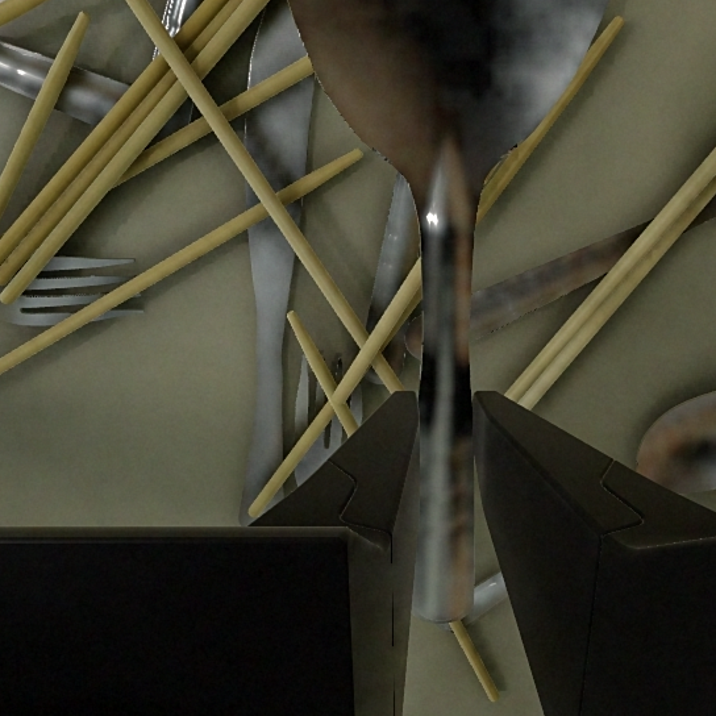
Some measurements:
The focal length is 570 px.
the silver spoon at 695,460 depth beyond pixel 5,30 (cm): 4.0
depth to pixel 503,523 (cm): 8.7
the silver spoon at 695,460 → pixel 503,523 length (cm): 15.7
